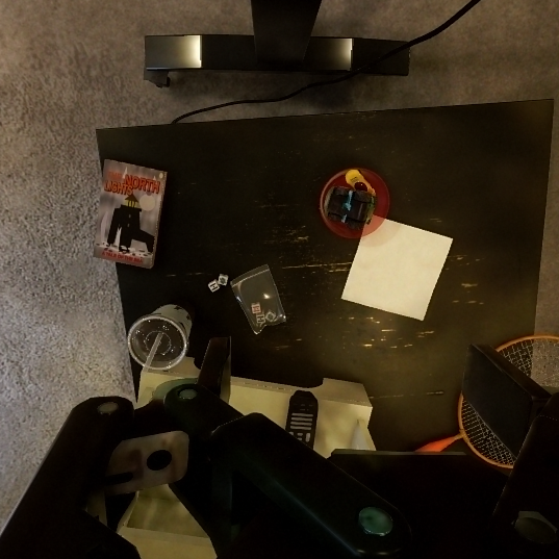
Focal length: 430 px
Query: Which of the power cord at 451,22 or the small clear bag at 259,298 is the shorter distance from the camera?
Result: power cord
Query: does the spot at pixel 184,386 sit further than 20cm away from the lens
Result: No.
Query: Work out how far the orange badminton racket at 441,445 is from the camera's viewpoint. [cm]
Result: 87.6
